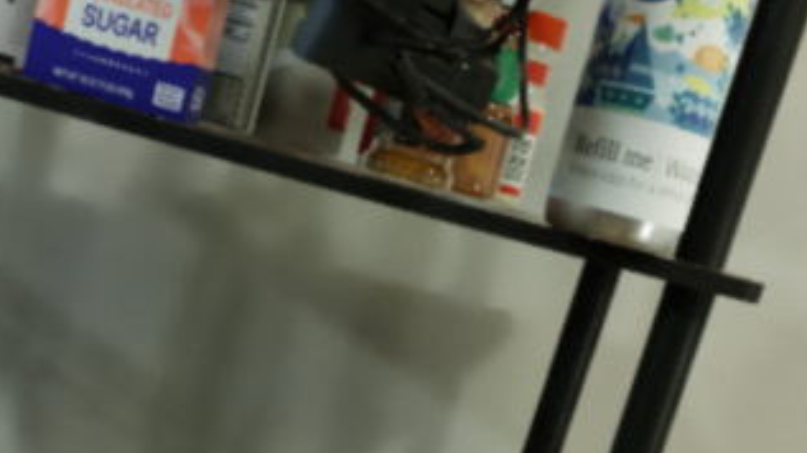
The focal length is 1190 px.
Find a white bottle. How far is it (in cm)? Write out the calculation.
Position in the image: (678, 44)
Edges: (580, 78), (717, 122)
Span in the image = √((717 − 580)² + (122 − 78)²) = 144 px
Physical span ≈ 7.5 cm
Depth = focal length × physical span ÷ span in the image = 1190 × 7.5 ÷ 144 = 62.0 cm
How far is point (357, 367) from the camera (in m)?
1.066
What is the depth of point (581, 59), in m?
1.019
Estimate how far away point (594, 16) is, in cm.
101.3
